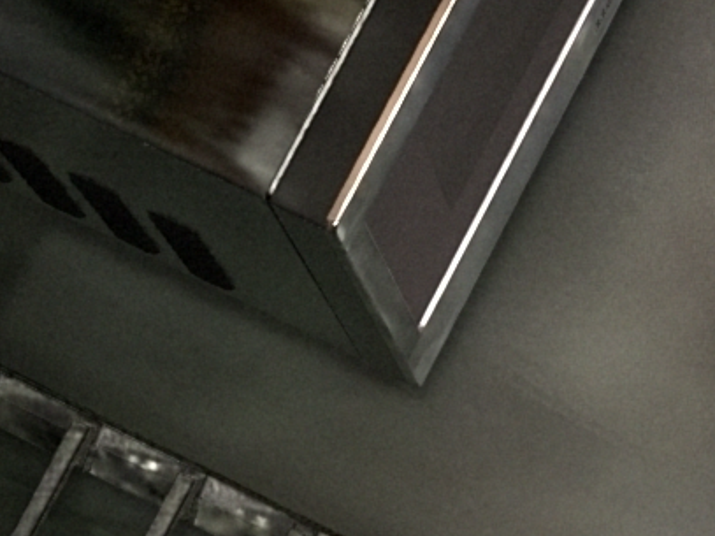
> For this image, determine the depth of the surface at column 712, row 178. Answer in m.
The surface at column 712, row 178 sits about 1.60 m away.
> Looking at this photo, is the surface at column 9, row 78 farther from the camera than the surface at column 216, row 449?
No.
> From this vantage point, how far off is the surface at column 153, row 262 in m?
Estimated at 1.63 m.
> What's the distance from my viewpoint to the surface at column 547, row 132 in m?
Approximately 1.58 m.
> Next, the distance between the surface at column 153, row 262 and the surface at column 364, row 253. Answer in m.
I get 0.29 m.
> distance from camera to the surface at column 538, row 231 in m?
Approximately 1.61 m.
